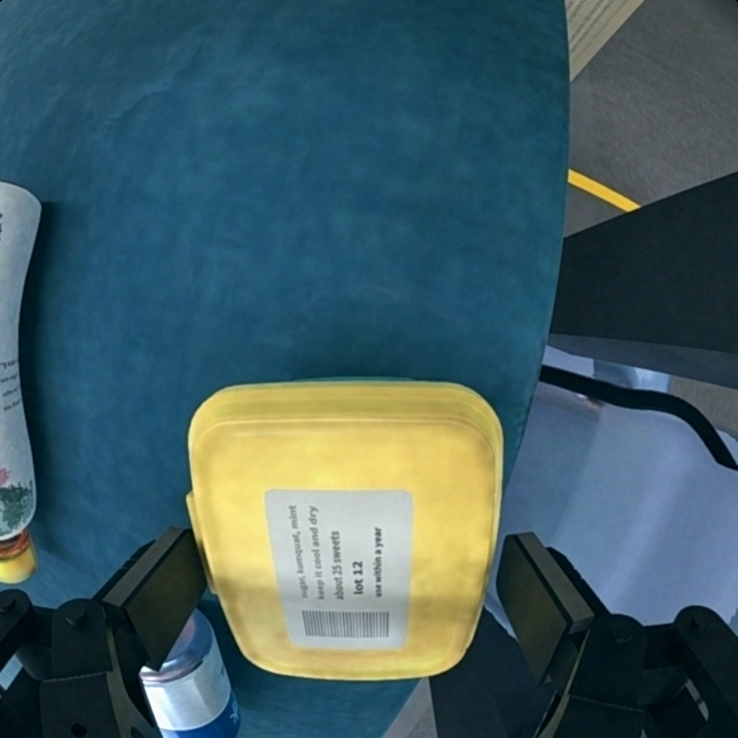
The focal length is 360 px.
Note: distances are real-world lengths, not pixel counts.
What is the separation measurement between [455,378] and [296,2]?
207 millimetres

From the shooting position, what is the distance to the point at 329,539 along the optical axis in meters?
0.069

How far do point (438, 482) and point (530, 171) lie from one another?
0.134 metres

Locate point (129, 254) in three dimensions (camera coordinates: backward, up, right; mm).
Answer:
(-131, 52, -108)

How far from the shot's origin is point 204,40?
116 millimetres

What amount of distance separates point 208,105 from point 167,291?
0.295ft

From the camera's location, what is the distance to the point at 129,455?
14.3 cm

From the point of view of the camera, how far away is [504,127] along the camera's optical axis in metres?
0.124

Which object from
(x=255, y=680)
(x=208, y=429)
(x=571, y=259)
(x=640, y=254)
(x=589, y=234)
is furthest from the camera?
(x=571, y=259)

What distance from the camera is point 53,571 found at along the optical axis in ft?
0.516

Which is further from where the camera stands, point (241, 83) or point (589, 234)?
point (589, 234)

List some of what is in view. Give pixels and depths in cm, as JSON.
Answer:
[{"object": "green yellow lidded tub", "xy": [287, 518], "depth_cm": 6.8}]

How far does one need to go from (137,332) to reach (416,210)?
0.129m

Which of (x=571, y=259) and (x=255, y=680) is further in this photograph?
(x=571, y=259)

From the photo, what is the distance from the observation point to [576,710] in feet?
0.083

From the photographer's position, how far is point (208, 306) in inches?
5.29

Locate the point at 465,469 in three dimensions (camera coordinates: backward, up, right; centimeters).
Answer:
(-6.7, -2.0, 1.9)

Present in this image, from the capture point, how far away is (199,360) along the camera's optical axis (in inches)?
5.40
